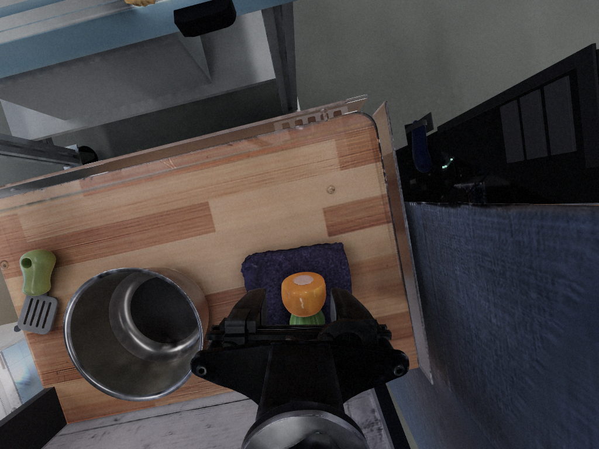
- Of the spot at (267, 389) and the spatula @ (35, 262), which has the smaller depth?
1) the spot at (267, 389)
2) the spatula @ (35, 262)
- 1)
- Of the silver metal bowl @ (138, 325) and the orange vegetable @ (307, 306), which has the smaller depth?
1) the silver metal bowl
2) the orange vegetable
- 2)
- Of the spot at (166, 48) and the spot at (257, 71), which has the smaller depth?
1) the spot at (166, 48)
2) the spot at (257, 71)
- 1)
- Of the spot at (178, 92) and the spot at (561, 49), which has the smaller depth?
1) the spot at (561, 49)
2) the spot at (178, 92)
- 2)
- Next, the distance between the silver metal bowl @ (138, 325) and the orange vegetable @ (307, 306).
1) 59.8 centimetres
2) 27.4 centimetres
3) 40.5 centimetres
4) 18.6 centimetres
- 4)
